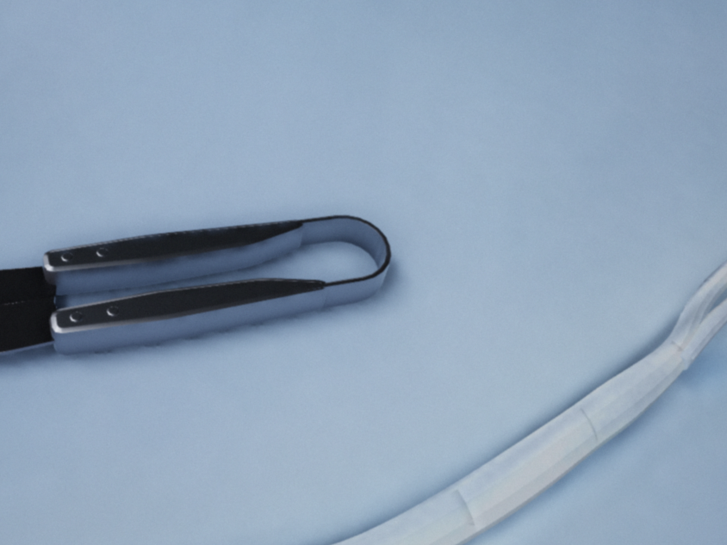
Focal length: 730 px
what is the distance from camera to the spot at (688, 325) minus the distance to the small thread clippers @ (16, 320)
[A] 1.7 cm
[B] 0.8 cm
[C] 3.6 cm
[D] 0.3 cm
[C] 3.6 cm
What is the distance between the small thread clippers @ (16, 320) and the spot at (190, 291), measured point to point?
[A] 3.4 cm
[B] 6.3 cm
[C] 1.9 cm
[A] 3.4 cm
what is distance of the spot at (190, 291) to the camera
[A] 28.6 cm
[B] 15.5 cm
[B] 15.5 cm
